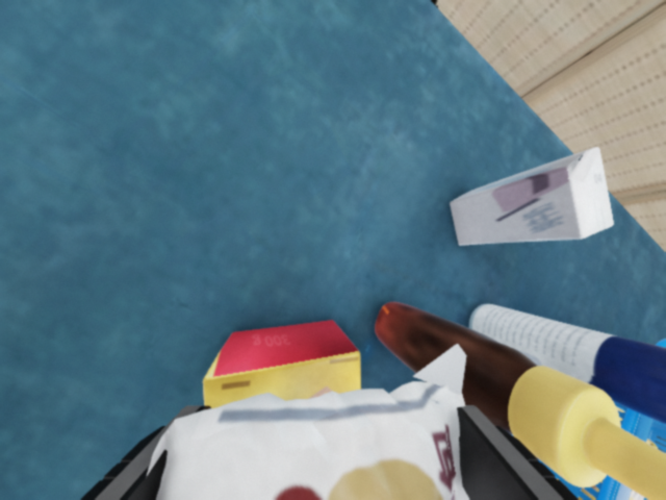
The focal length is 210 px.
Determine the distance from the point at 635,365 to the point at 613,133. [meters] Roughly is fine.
0.89 meters
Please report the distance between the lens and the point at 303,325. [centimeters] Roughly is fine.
20 centimeters
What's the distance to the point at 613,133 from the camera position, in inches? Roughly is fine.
24 inches
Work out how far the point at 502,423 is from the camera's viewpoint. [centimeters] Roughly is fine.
10 centimeters
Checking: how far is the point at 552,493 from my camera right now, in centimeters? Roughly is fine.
4 centimeters
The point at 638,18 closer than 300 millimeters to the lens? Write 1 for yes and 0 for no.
0
